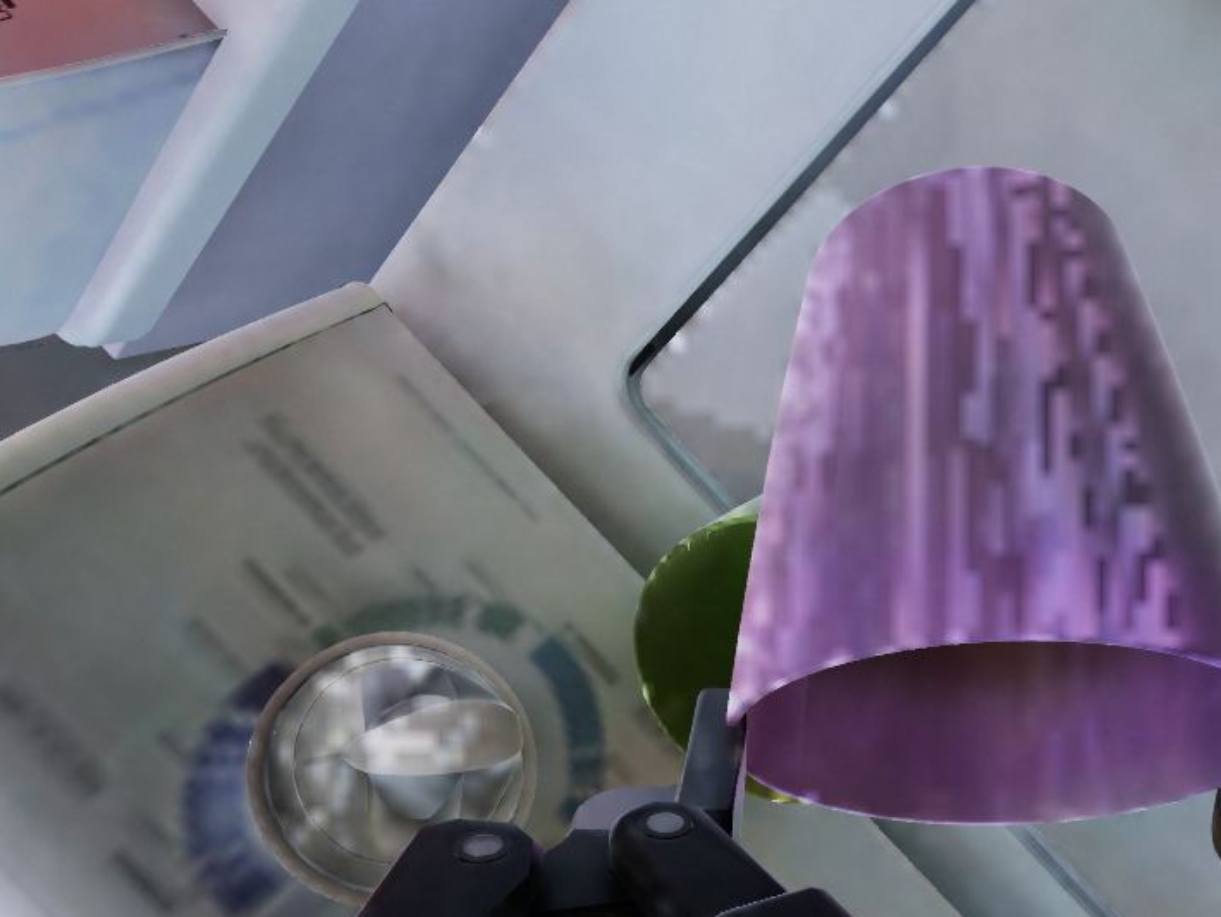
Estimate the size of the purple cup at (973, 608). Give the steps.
Physical size: about 10.4 cm
Edges: (847, 215), (1043, 823)
Size in the image = sqrt((1043 - 847)^2 + (823 - 215)^2) = 639 px
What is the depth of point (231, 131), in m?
0.367
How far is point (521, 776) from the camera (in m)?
0.289
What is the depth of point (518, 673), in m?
0.303
